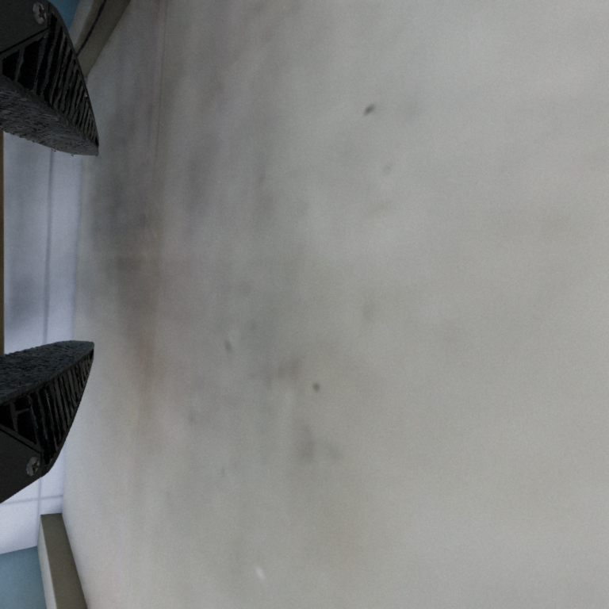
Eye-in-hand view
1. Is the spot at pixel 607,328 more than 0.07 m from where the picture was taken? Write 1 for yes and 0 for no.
1
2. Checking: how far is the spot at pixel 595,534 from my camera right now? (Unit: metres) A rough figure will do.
0.14 m
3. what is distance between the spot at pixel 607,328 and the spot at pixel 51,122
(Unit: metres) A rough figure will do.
0.16 m
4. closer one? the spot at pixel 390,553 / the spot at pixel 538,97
The spot at pixel 538,97
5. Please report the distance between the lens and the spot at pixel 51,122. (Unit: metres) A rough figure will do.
0.15 m
